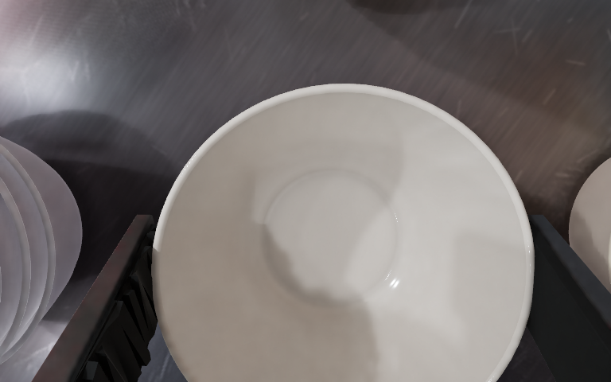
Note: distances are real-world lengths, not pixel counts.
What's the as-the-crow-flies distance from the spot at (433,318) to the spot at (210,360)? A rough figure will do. Approx. 7 cm.
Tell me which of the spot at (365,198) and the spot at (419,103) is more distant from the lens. The spot at (365,198).
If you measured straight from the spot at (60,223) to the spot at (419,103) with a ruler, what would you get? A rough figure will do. Approx. 12 cm.
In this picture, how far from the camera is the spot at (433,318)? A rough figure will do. Approx. 12 cm.
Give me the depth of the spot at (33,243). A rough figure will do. Approx. 12 cm.
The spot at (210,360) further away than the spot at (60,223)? No.
